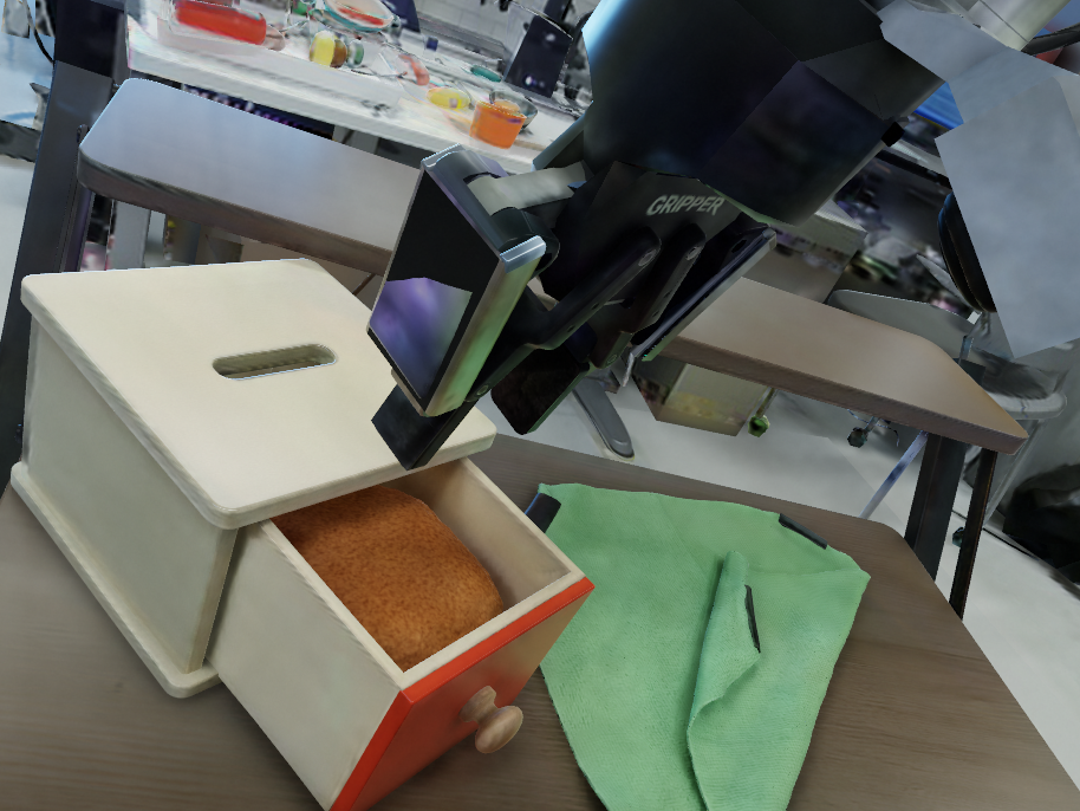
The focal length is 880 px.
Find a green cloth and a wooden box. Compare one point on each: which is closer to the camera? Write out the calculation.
Green cloth: pixel (726, 715), depth ≈ 47.3 cm
Wooden box: pixel (268, 409), depth ≈ 35.1 cm
Comparison: 35.1 < 47.3
Closer to the camera: wooden box
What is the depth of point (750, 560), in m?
0.607
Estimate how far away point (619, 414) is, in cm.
227.2
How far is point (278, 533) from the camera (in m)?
0.320
